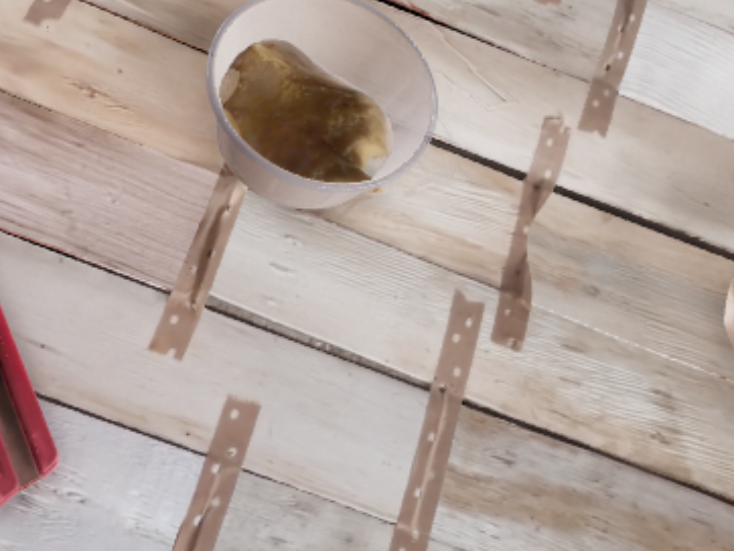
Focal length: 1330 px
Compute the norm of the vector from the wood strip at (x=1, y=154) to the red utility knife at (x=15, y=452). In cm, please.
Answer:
Straight line: 15.9 centimetres.
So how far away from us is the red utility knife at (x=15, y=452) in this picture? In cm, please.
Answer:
60.3 centimetres or so.
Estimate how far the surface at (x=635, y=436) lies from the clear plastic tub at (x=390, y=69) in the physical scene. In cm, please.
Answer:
Close to 23.2 centimetres.
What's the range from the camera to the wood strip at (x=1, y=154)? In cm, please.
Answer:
67.0 centimetres, roughly.
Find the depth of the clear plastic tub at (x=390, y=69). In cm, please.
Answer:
Looks like 71.1 centimetres.
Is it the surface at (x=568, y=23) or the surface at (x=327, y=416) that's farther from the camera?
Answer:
The surface at (x=568, y=23) is the farther one.
